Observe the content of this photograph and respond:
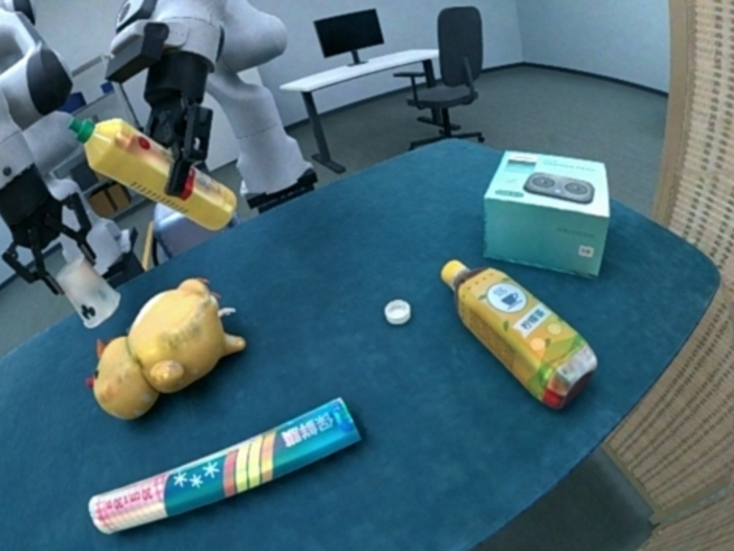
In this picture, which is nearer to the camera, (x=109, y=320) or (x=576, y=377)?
(x=576, y=377)

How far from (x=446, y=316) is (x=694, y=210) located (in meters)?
0.467

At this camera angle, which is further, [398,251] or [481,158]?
[481,158]

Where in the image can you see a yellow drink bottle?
[510,321]

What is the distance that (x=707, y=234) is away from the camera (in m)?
0.401

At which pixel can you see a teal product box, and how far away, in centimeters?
[536,208], 40.2 centimeters

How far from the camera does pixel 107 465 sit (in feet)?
1.051

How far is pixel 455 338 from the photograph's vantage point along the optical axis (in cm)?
39.4

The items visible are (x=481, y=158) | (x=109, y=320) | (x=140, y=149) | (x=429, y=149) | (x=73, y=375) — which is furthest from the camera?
(x=429, y=149)

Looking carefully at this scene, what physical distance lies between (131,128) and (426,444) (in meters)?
0.423

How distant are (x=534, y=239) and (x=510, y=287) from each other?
0.118 meters

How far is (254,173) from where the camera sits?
759 millimetres

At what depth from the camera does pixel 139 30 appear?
0.841 feet

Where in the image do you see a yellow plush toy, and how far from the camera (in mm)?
(133, 377), 334 mm

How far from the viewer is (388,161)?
82.2 cm

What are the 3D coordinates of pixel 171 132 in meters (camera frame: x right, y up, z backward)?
(-0.203, 0.155, -0.323)

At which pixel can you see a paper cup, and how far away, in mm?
[72,280], 361 mm

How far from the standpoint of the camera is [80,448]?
1.120 feet

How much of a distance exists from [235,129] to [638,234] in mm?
789

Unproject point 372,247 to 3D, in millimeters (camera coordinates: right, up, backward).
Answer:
(9, 44, -561)

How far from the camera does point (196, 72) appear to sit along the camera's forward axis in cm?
33.0
